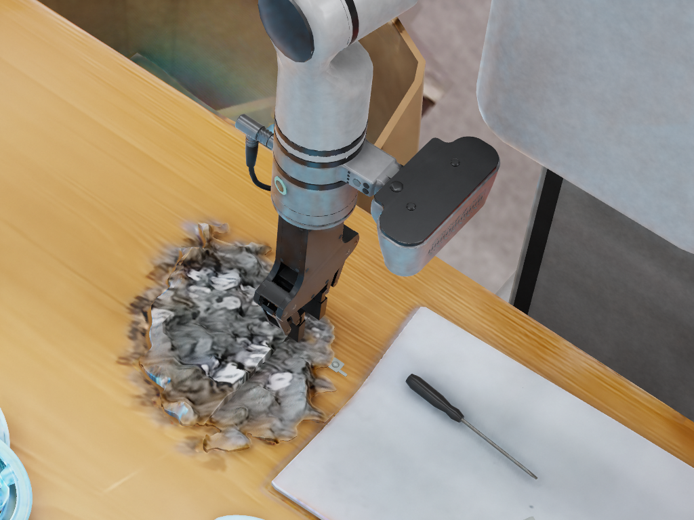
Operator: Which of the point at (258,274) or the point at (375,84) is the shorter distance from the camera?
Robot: the point at (258,274)
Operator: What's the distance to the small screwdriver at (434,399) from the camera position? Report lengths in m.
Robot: 1.29 metres
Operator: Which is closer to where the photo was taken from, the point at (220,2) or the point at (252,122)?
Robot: the point at (252,122)
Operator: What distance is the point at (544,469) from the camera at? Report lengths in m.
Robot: 1.27 metres
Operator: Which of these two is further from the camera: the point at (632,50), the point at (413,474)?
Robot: the point at (413,474)
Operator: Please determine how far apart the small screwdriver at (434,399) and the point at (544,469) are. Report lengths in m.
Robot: 0.09 metres
